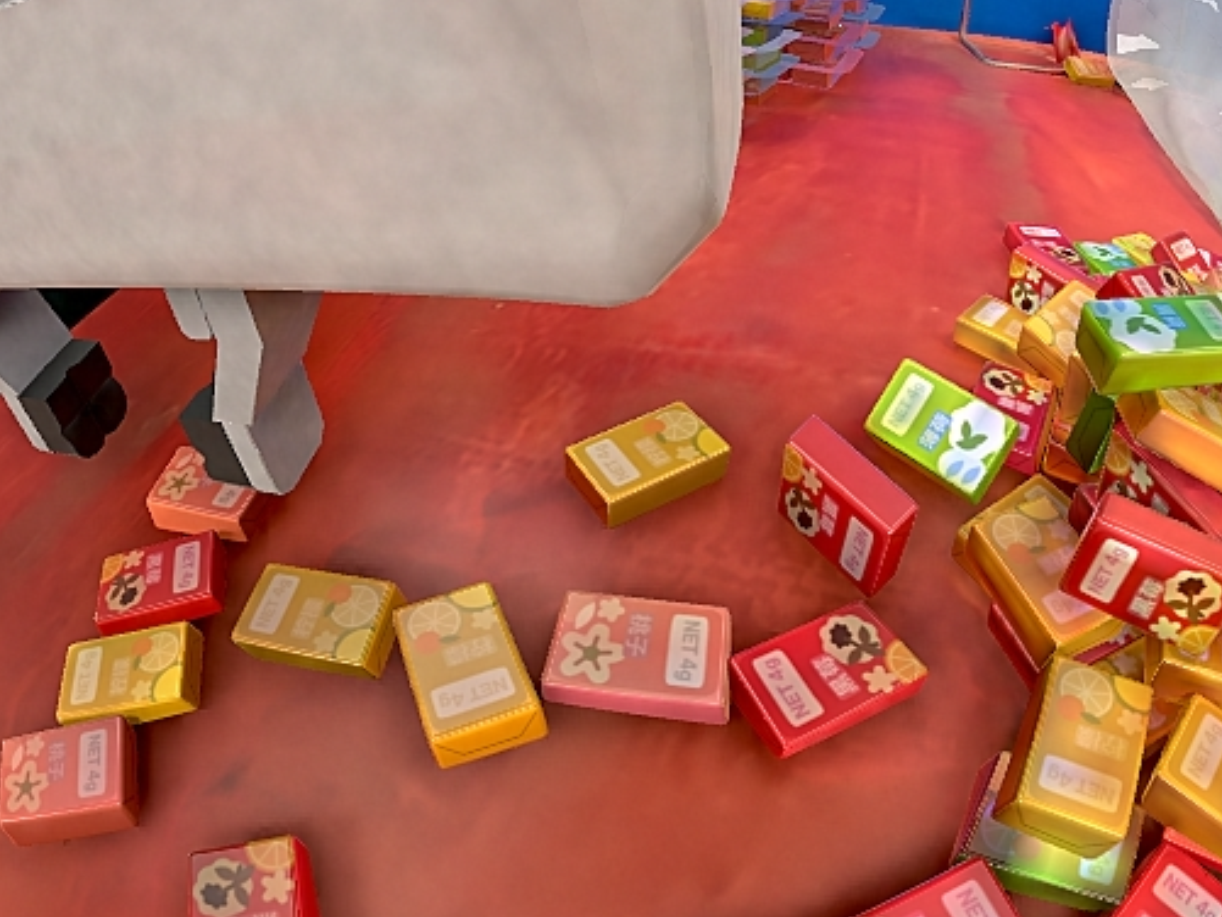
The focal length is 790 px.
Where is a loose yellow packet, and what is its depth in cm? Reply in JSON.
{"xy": [645, 449], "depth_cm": 14.2}
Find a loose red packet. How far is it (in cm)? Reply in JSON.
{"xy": [847, 652], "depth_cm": 10.8}
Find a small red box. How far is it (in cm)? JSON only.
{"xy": [964, 910], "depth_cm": 7.8}
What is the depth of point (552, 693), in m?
0.110
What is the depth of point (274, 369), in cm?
10.7
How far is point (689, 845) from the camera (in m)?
0.095
